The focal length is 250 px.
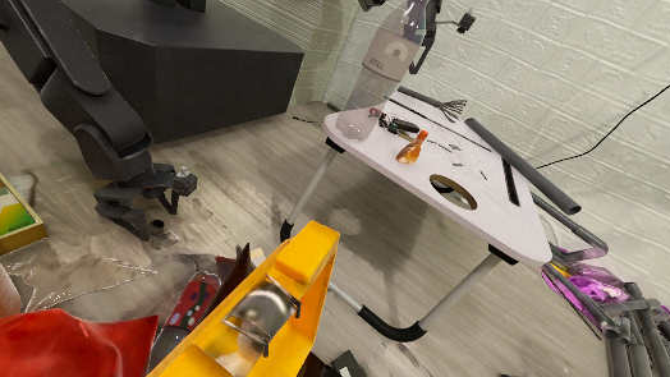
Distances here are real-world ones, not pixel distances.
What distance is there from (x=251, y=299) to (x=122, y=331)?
0.914ft

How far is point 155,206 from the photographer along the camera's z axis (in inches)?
18.17

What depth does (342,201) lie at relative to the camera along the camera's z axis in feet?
2.400

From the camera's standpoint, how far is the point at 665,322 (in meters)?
0.900

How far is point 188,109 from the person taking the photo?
54.3cm

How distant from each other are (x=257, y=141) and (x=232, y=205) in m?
0.301

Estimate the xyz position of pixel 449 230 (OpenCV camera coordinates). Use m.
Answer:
(0.348, 0.132, 0.853)

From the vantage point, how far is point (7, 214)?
0.312m

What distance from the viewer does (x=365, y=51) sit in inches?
44.80

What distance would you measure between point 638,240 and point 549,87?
0.601 metres

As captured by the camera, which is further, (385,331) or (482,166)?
(482,166)

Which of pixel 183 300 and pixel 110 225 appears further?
pixel 110 225

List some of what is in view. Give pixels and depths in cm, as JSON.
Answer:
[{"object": "crumpled clear film", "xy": [40, 270], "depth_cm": 29.8}, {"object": "clear water bottle", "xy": [356, 116], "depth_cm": 38.4}]

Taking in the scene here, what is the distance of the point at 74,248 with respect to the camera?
34.9 cm

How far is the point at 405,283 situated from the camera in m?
0.602

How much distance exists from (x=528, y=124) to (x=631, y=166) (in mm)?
303

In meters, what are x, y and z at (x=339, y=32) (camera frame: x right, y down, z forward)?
(0.005, -0.658, 1.079)

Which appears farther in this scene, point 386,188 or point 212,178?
point 386,188
